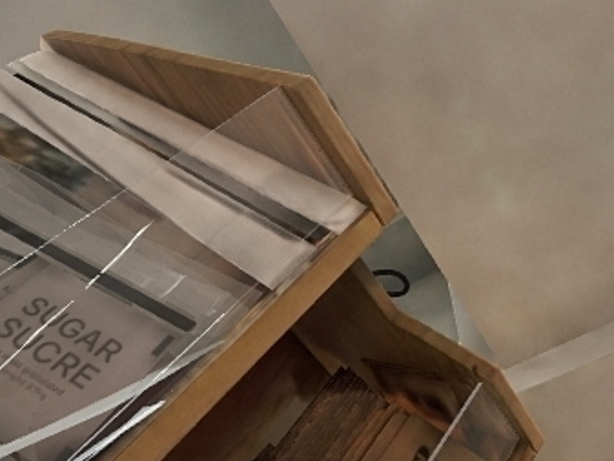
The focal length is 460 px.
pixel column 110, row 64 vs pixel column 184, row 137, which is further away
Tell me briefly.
Pixel column 110, row 64 is the more distant one.
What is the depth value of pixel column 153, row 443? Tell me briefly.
It's roughly 119 millimeters from the lens.
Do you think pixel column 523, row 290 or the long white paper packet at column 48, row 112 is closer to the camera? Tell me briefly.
Looks like the long white paper packet at column 48, row 112.
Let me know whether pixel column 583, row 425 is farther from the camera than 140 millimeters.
yes
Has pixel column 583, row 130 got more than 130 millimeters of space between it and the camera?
yes
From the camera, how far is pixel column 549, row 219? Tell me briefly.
About 245 millimeters from the camera.
